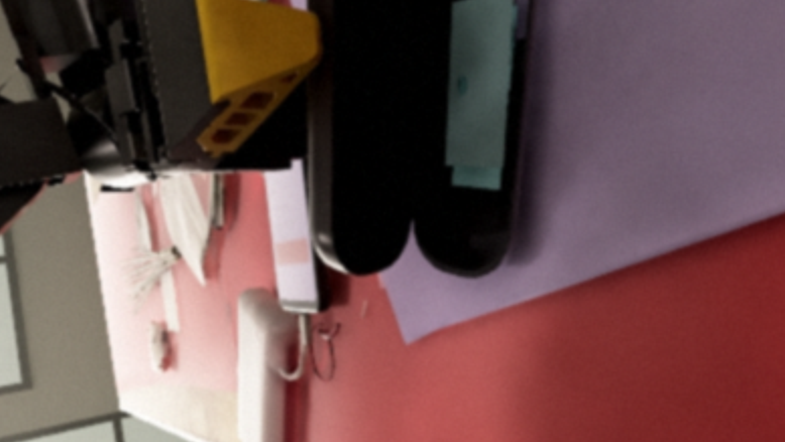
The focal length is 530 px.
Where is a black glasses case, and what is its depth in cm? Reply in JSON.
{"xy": [360, 112], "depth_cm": 21.6}
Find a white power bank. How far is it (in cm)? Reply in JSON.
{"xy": [277, 422], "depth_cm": 42.0}
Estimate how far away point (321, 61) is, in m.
0.177
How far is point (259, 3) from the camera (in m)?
0.169
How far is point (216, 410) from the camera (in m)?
0.684
